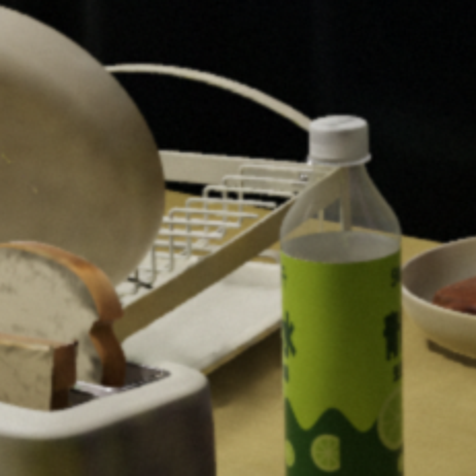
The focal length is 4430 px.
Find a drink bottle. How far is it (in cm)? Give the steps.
Location: (355, 258)
Edge pixels: (282, 316), (401, 315)
Size in pixels = sqrt((401 - 282)^2 + (316 - 315)^2) = 119 px
Physical size: about 6.2 cm
Depth = focal length * physical size / size in pixels = 4430 * 6.2 / 119 = 230.8 cm
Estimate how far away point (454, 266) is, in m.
2.737
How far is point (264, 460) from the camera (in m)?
2.444
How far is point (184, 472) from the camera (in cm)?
202.3
